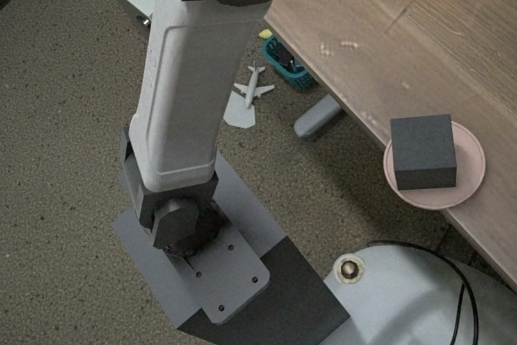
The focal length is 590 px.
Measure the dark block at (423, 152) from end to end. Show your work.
Physical size ~ 7.1 cm
Endpoints: (421, 116), (426, 189)
Size in the image = sqrt((426 - 421)**2 + (189 - 116)**2) = 73 px
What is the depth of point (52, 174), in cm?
175.0
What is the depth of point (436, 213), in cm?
140.4
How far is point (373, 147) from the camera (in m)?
1.524
